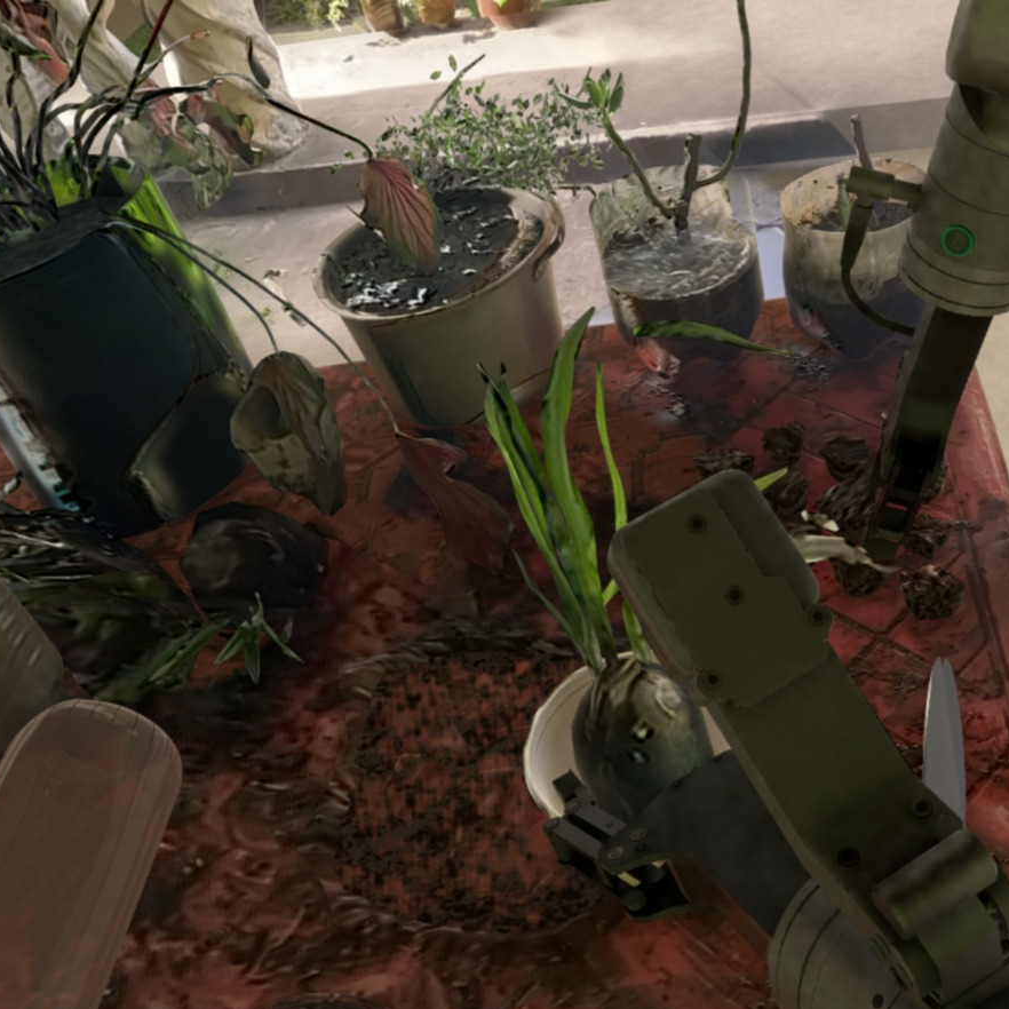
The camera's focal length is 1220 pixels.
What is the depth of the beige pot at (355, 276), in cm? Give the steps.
True span ≈ 24.8 cm
Edge pixels: (400, 415), (505, 107)
Span in pixels = √((505 - 400)² + (415 - 107)²) = 325 px
Distance from the camera = focal length · true span / span in pixels = 1220 · 24.8 / 325 = 93.1 cm
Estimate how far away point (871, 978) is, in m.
0.289
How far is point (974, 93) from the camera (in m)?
0.472
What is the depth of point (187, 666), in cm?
74.1
